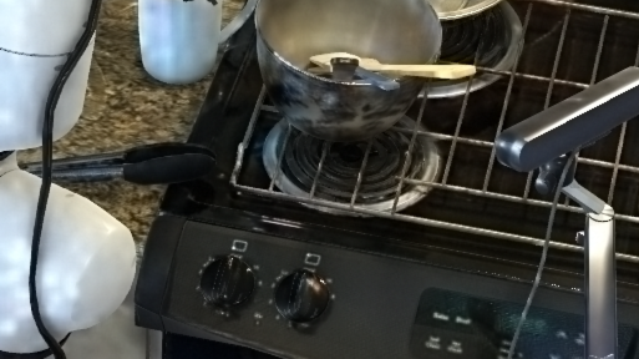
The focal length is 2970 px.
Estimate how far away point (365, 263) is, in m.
3.016
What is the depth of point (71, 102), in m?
2.443
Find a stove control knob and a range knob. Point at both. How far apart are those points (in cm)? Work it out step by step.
Stove control knob: at (231, 291), depth ≈ 298.6 cm
Range knob: at (294, 306), depth ≈ 297.3 cm
Gap across the image ≈ 6.6 cm
Depth gap = 298.6 - 297.3 = 1.3 cm
Total distance = √(gap across the image² + depth gap²) = √(6.6² + 1.3²) = 6.7 cm
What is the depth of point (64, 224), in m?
2.461
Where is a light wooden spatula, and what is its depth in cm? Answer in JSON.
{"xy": [420, 69], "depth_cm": 300.7}
